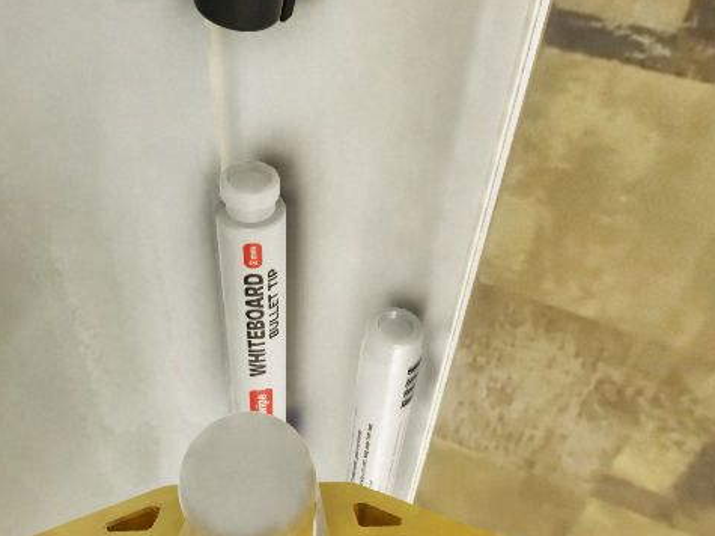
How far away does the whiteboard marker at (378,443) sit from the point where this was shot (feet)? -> roughly 0.6 ft
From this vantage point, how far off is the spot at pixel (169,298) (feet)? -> roughly 0.5 ft
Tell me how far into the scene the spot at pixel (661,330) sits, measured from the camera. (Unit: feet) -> roughly 3.8 ft
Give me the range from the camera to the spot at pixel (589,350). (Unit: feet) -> roughly 4.1 ft
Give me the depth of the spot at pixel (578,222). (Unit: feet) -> roughly 3.6 ft
